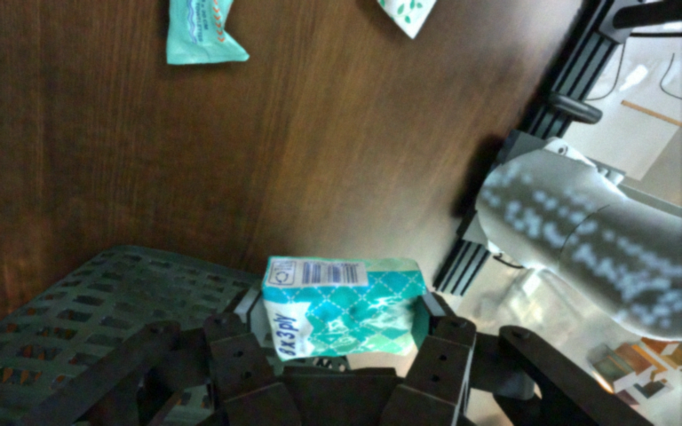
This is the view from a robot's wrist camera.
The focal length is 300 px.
Prompt: Sideways, where's the teal packet @ (187, 43) compared to the fingertips?
[A] right: 158 mm
[B] left: 158 mm
Response: B

Prompt: Determine if the end effector, advanced 400 mm along its pointing direction, would still be short of the teal packet @ (187, 43).
[A] No
[B] Yes
Response: A

Prompt: how far up or down should you move the gripper, in its own frame, to line up on the teal packet @ (187, 43)?
[A] up: 191 mm
[B] down: 191 mm
Response: A

